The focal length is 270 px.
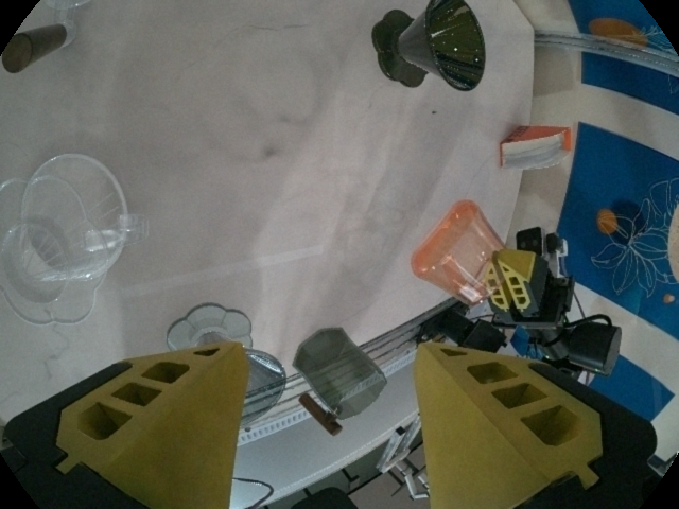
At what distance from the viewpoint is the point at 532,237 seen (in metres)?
0.28

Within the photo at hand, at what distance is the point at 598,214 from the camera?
1.511 feet

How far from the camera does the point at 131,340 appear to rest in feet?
0.67

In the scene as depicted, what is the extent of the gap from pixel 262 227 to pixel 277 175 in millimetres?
51

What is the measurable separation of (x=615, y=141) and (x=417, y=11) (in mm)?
598

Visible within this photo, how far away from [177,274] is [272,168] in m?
0.13

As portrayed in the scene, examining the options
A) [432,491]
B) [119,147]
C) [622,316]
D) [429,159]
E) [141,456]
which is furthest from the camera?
[622,316]

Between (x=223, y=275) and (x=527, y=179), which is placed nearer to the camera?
(x=223, y=275)

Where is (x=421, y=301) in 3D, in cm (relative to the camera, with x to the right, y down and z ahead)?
(15.5, 8.9, 48.8)

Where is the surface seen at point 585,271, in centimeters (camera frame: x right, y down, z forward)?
(66.1, 4.7, 51.6)

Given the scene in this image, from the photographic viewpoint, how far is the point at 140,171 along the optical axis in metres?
0.17

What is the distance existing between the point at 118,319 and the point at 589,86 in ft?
3.27

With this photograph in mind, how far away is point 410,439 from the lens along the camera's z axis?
90.3 centimetres

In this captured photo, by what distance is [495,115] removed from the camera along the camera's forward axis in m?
0.41

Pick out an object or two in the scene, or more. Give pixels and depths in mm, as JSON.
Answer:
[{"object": "orange jug", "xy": [476, 271], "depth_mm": 236}, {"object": "grey pitcher", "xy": [344, 399], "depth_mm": 344}, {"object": "white paper coffee filters", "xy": [534, 162], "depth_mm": 431}, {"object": "dark green coffee dripper", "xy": [445, 24], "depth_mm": 201}, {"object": "clear dripper", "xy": [51, 217], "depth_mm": 87}]

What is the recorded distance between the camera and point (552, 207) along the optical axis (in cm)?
57.4

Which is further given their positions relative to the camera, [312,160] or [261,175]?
[312,160]

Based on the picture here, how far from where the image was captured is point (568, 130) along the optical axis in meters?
0.39
